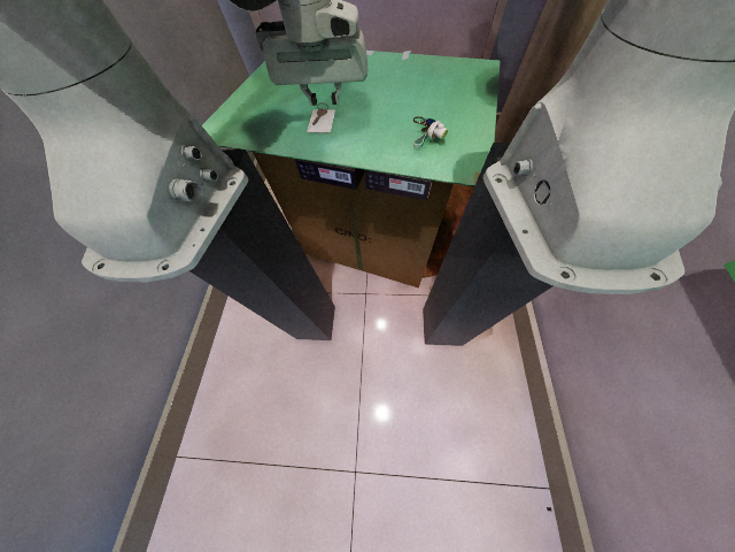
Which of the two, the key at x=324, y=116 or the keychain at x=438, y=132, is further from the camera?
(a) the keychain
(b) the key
(b)
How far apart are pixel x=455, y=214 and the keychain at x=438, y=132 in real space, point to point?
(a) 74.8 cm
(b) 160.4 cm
(a)
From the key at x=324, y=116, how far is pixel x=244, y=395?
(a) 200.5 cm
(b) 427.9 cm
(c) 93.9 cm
(c)
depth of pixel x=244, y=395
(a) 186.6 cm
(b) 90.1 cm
(b)
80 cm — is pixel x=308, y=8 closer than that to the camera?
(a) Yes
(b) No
(a)
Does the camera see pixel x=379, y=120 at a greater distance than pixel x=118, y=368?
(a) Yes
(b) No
(b)
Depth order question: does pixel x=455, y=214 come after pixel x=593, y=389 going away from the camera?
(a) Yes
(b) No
(a)
